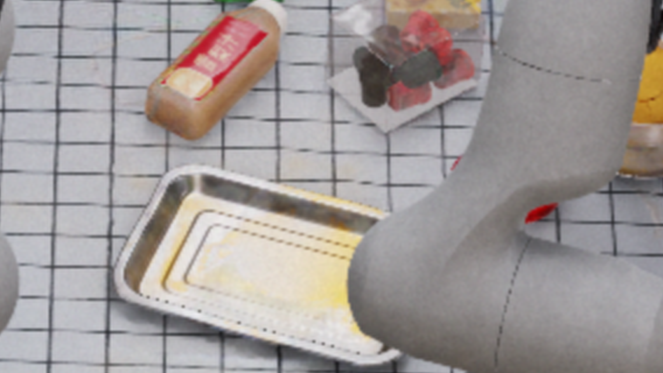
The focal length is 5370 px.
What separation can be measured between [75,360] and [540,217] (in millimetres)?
434

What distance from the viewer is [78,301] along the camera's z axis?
4.47m

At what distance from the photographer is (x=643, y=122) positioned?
15.102 feet

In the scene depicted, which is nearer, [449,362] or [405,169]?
[449,362]

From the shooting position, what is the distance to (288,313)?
4.48m

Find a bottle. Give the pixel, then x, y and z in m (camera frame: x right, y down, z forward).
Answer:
(213, 71), at (-0.102, -0.100, 4.632)

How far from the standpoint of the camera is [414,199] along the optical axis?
4.59m

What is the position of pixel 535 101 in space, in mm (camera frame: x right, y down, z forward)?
(149, -62, 3914)

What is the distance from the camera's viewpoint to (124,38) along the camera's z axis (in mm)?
4717

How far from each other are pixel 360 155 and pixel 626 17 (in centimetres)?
74.9

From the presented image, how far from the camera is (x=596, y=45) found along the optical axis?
390.1 cm

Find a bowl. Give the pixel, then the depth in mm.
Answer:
[636,143], 4611 mm

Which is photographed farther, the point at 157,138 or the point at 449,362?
the point at 157,138

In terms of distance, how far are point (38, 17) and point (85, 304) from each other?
363mm

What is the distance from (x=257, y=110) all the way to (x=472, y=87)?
193mm

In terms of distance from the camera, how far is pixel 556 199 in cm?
394.6

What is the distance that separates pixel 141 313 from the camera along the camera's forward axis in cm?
446.8

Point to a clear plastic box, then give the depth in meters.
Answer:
(442,29), 4.636 meters

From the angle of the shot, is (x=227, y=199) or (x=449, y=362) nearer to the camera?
(x=449, y=362)

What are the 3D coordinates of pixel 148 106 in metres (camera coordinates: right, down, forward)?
(-0.158, -0.069, 4.622)
